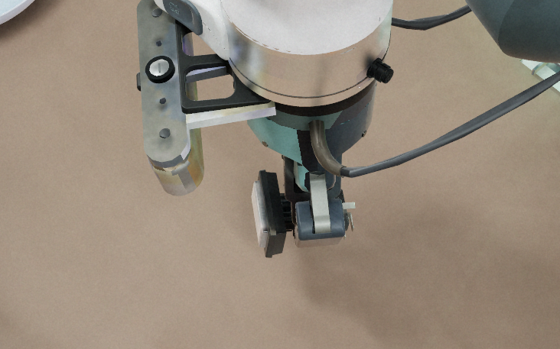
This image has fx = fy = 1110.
| camera proximity point (x=42, y=30) vs point (x=219, y=103) | Point (x=219, y=103). |
| measured depth of point (x=549, y=299) | 78 centimeters. |
| sensor-to-point (x=271, y=66) distance | 55 centimeters. |
| range to point (x=208, y=336) | 77 centimeters. |
| point (x=524, y=231) depth (from camera) | 81 centimeters. |
| camera-to-point (x=326, y=289) distance | 79 centimeters. |
